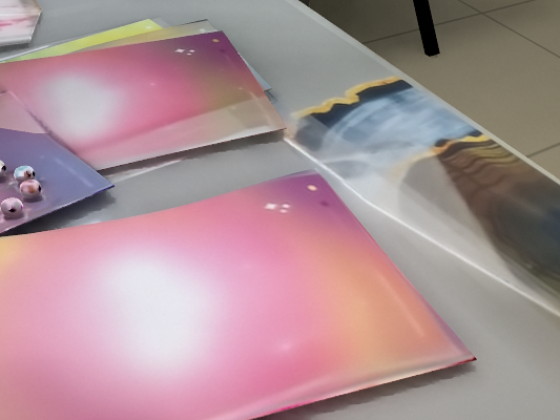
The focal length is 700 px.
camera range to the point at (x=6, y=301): 0.6 feet
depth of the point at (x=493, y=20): 6.8 feet
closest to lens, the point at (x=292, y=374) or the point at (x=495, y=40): The point at (x=292, y=374)
